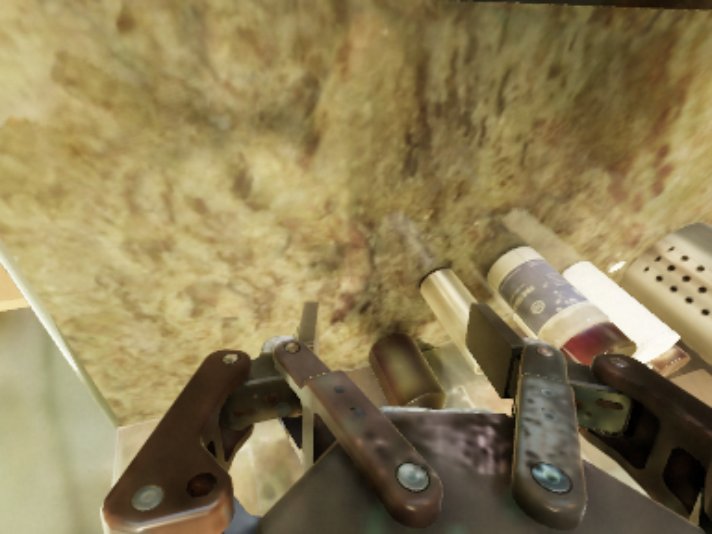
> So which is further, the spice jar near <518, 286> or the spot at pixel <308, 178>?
Out of the spice jar near <518, 286> and the spot at pixel <308, 178>, the one further from the camera is the spice jar near <518, 286>.
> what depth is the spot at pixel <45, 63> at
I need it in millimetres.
The spot at pixel <45, 63> has a depth from the camera of 132 mm.
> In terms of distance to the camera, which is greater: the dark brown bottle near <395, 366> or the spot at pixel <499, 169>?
Of the dark brown bottle near <395, 366> and the spot at pixel <499, 169>, the camera is farther from the dark brown bottle near <395, 366>.
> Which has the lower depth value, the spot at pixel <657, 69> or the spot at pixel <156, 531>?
Between the spot at pixel <657, 69> and the spot at pixel <156, 531>, the one closer to the camera is the spot at pixel <156, 531>.
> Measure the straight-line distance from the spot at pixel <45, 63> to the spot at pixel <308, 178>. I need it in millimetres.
The distance of the spot at pixel <45, 63> from the spot at pixel <308, 178> is about 121 mm.
